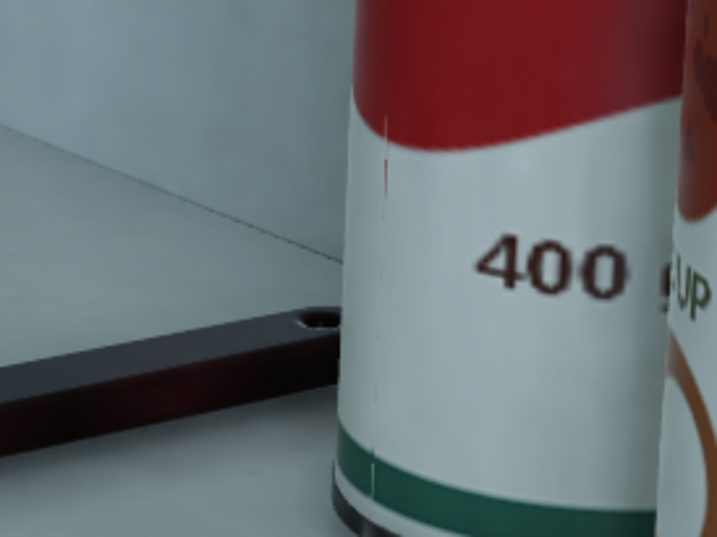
Along the viewing direction, how far away is the spot at (406, 17)?
A: 5.167 metres
B: 1.290 metres
C: 2.582 metres
D: 0.645 metres
-> D
Along the viewing direction, how far away is the spot at (100, 174)?
A: 0.826 metres
B: 0.573 metres
-> A
Along the viewing direction, how far away is the spot at (273, 116)?
A: 1.647 metres
B: 0.791 metres
-> B
Along the viewing direction, how far away is the spot at (422, 223)?
A: 0.403 metres
B: 1.046 metres
C: 0.649 metres
-> C
Along the viewing direction, how far away is the spot at (590, 168)?
A: 0.301 metres
B: 0.636 metres
-> B
Along the viewing direction, how far away is the spot at (218, 433)?
A: 1.147 metres
B: 0.708 metres
-> B
Guess how far the spot at (98, 174) is from the lens.
A: 0.195 metres
B: 0.510 metres
C: 0.315 metres
D: 0.826 metres
-> D
I need the actual distance from the spot at (422, 223) to the spot at (406, 17), not the on-screen one.
A: 0.013 metres
B: 0.054 metres
C: 0.107 metres
D: 0.027 metres
-> D
